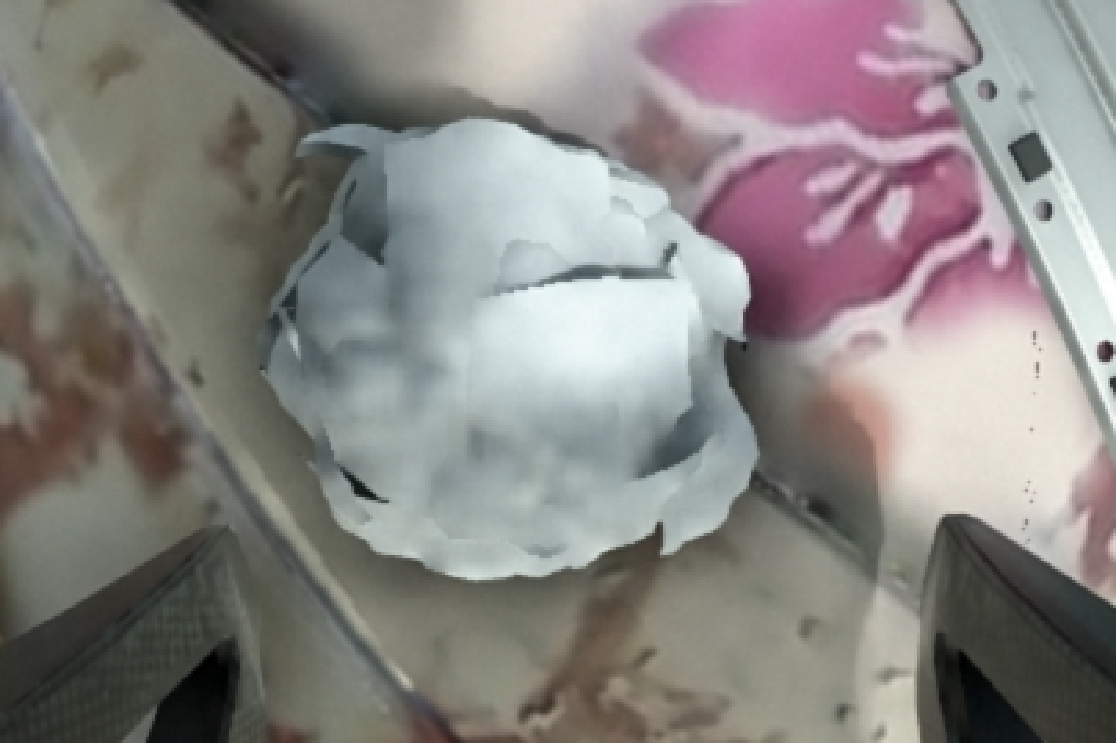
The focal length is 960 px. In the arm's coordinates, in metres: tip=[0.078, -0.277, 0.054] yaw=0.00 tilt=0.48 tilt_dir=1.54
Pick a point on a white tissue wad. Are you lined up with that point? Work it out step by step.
White tissue wad: at (504, 310)
Going straight down, the gripper lands at: (579, 566)
Error right in the picture ≈ -0.006 m
Error up in the picture ≈ 0.028 m
Picture right, in the arm's axes = (cos(yaw), sin(yaw)) = (cos(0.00), sin(0.00)) = (1.000, 0.000)
Picture up, in the arm's axes = (-sin(yaw), cos(yaw)) = (0.000, 1.000)
Move = error right × picture right + error up × picture up = -0.006 × (1.000, 0.000) + 0.028 × (0.000, 1.000) = (-0.006, 0.028) m
Target = tip + move = (0.078, -0.277) + (-0.006, 0.028) = (0.072, -0.249) m
Distance to move = √((-0.006)² + 0.028²) = 0.029 m
Lined up (within 0.02 m)? 0.029 ≥ 0.02, so no
